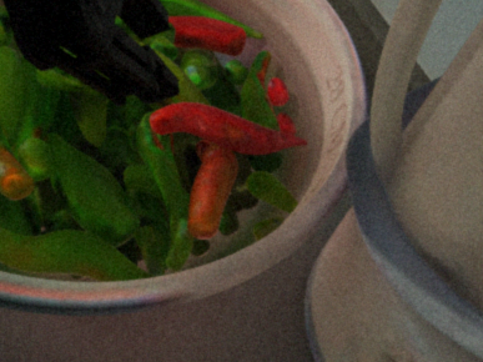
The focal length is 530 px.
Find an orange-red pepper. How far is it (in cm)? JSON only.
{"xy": [206, 189], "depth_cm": 27.1}
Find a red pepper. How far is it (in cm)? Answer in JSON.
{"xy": [167, 120], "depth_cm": 28.4}
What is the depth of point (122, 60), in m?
0.19
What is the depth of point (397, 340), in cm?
22.4
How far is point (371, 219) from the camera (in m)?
0.20
